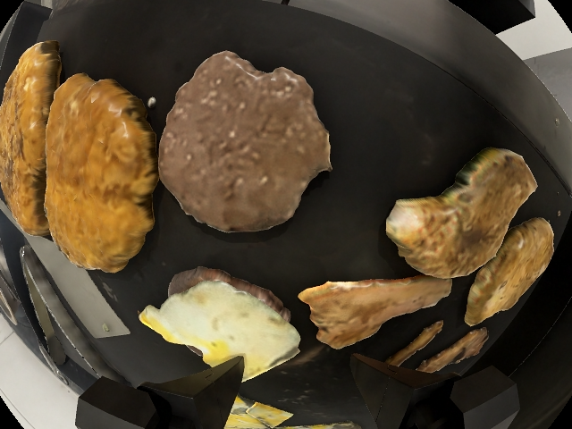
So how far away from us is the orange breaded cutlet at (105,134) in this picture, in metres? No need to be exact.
0.10
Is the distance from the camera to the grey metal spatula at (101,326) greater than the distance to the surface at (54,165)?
Yes
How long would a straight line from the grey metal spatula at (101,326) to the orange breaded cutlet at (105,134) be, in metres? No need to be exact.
0.24
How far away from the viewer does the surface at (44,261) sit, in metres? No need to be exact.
0.17
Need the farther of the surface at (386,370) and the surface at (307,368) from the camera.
surface at (307,368)
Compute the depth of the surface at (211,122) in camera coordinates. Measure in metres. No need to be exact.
0.11
